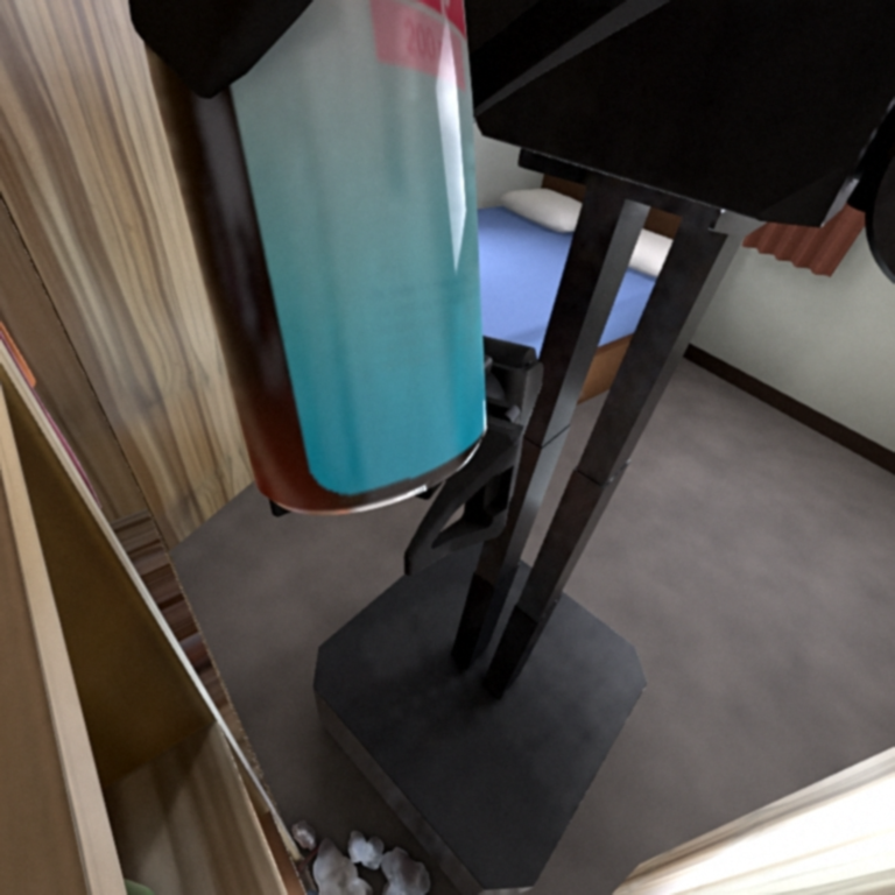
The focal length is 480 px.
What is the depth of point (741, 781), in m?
1.224
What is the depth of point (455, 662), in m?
1.111
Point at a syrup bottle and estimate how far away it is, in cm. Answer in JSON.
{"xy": [354, 418], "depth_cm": 8.7}
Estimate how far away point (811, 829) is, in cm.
50.4
